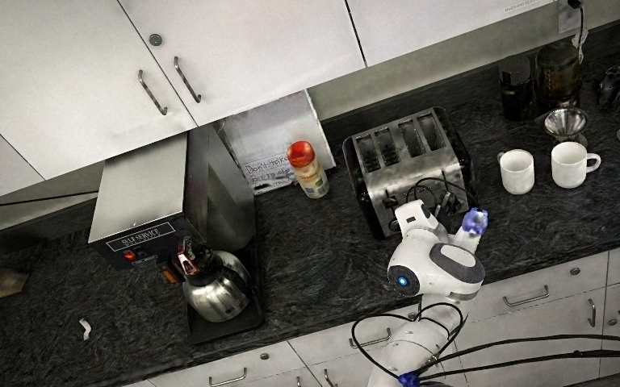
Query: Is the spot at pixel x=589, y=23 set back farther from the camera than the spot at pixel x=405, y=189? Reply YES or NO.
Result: YES.
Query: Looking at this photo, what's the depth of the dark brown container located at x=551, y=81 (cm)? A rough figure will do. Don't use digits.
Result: One hundred forty-three centimetres.
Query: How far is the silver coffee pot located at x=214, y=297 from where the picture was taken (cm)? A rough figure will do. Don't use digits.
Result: One hundred thirty-eight centimetres.
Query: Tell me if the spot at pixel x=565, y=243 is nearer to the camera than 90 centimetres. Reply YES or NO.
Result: NO.
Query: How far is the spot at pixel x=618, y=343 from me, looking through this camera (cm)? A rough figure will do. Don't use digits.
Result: One hundred sixty-four centimetres.
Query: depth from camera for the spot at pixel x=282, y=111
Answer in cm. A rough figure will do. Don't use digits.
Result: One hundred sixty-two centimetres.
